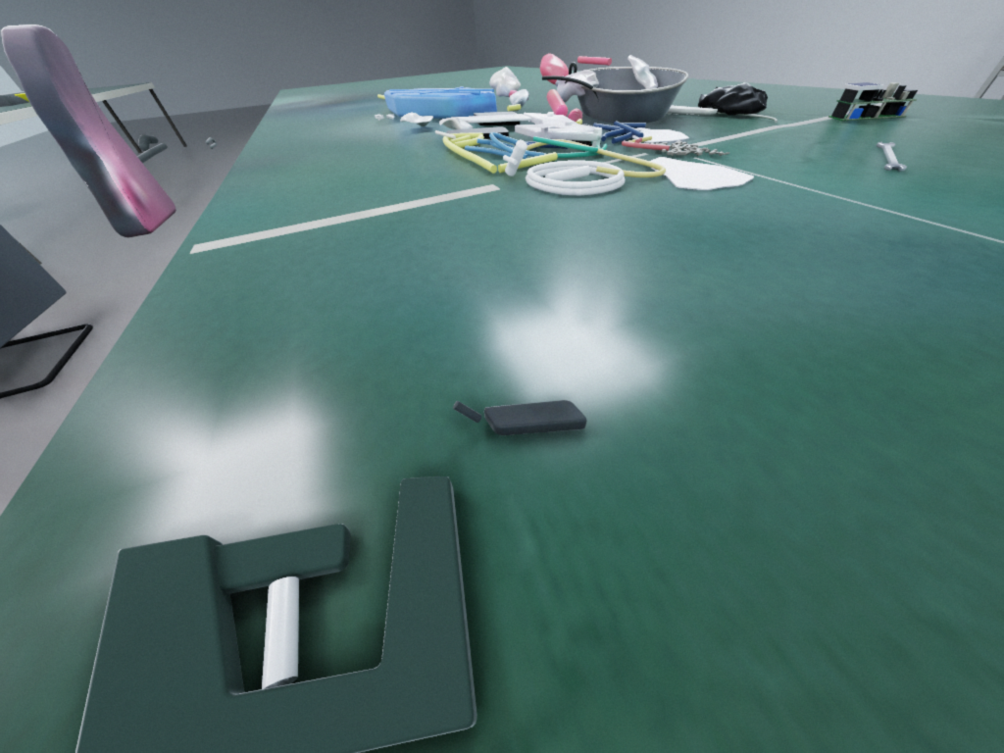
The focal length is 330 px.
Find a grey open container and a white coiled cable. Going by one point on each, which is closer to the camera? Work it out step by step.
Grey open container: pixel (628, 86), depth: about 68.1 cm
White coiled cable: pixel (583, 170), depth: about 37.5 cm
Comparison: 37.5 < 68.1
Closer: white coiled cable
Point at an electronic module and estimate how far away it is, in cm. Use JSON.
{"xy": [873, 112], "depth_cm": 51.0}
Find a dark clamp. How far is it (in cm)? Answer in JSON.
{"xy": [155, 669], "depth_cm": 8.8}
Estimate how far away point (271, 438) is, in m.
0.15
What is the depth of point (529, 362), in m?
0.18
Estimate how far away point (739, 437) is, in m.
0.14
